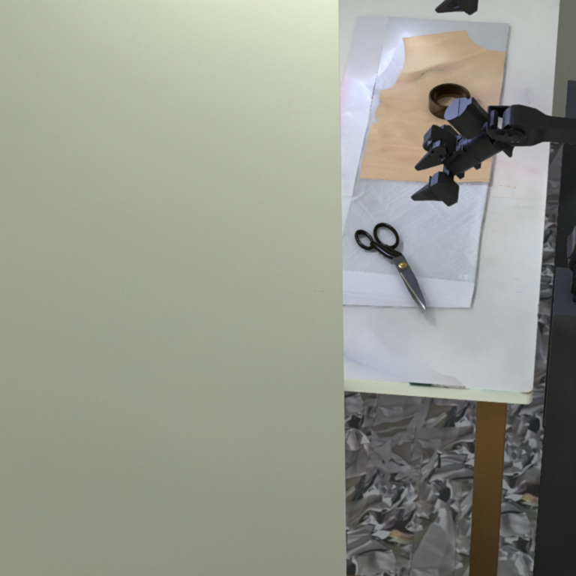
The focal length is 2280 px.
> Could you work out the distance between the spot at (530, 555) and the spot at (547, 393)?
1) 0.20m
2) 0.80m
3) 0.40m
2
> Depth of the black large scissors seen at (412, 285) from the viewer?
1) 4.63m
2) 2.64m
1
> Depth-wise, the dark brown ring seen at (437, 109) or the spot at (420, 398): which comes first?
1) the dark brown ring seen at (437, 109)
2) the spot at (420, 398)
1
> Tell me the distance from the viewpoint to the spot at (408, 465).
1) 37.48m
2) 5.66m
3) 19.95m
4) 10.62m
2
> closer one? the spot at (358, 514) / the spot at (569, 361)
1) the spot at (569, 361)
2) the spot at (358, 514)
1
